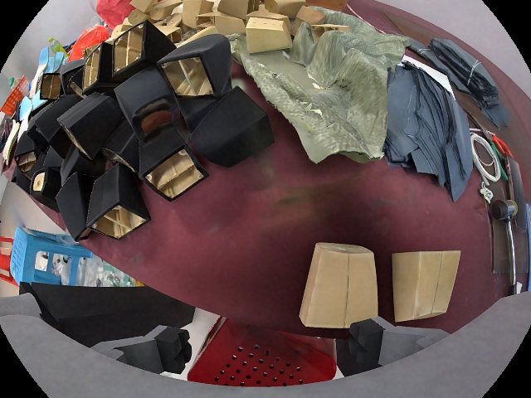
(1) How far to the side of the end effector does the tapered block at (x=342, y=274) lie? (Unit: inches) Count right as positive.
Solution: +2.1
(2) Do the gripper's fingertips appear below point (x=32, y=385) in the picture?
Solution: no
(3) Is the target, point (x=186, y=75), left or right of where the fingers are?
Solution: left
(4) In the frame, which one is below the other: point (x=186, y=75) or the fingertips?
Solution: the fingertips
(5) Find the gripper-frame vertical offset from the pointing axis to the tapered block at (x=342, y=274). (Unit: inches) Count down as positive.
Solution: -0.8
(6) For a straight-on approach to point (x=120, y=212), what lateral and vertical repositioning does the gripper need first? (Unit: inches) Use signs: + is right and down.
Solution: [-6.6, -2.8]
